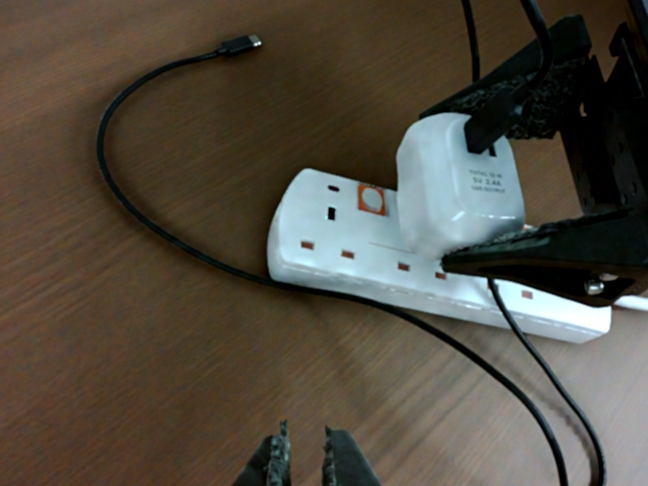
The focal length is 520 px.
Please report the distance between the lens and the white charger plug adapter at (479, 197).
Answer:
approximately 0.215 meters
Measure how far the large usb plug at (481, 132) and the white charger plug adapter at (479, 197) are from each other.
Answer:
approximately 0.026 meters
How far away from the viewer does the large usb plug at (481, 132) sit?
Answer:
approximately 0.212 meters
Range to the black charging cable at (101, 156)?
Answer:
approximately 0.268 meters
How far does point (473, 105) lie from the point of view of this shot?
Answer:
approximately 0.240 meters
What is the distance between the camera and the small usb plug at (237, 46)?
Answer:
approximately 0.342 meters
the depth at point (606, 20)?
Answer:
approximately 0.511 meters
